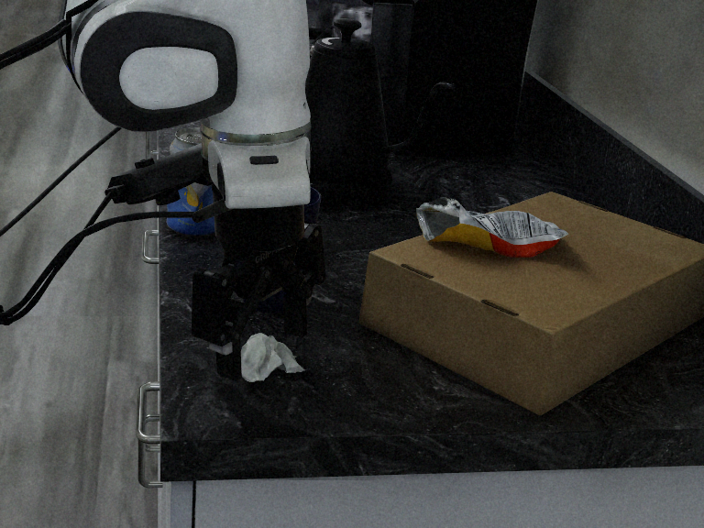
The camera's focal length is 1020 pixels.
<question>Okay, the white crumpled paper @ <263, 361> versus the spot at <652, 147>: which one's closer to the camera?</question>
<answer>the white crumpled paper @ <263, 361></answer>
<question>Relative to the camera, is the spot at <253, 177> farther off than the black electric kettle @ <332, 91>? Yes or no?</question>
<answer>no</answer>
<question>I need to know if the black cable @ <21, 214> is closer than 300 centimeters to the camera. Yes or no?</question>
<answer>yes</answer>
